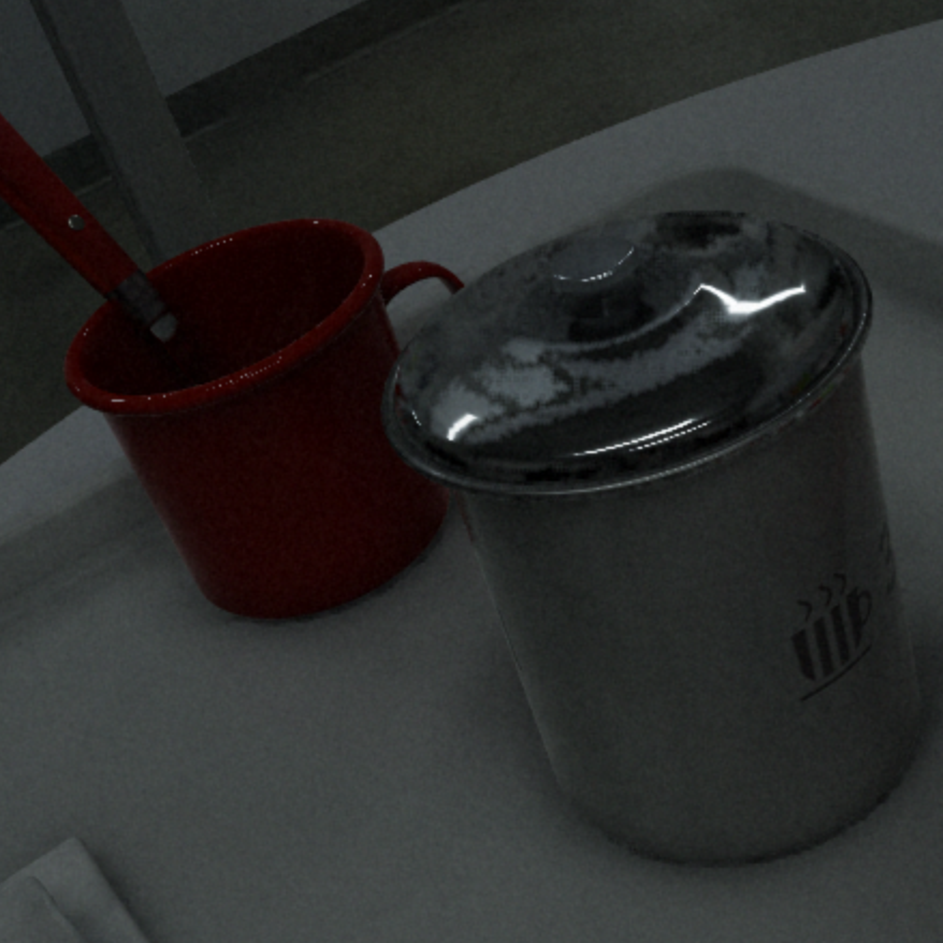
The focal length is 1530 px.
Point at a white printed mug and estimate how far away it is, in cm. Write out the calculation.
Position in the image: (707, 643)
Opposite edges: (528, 700), (899, 577)
Apparent size = √((899 − 528)² + (700 − 577)²) = 391 px
Real size ≈ 7.6 cm
Depth = focal length × real size / apparent size = 1530 × 7.6 / 391 = 29.7 cm
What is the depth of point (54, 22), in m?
1.285
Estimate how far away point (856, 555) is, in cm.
28.0
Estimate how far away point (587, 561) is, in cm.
26.8
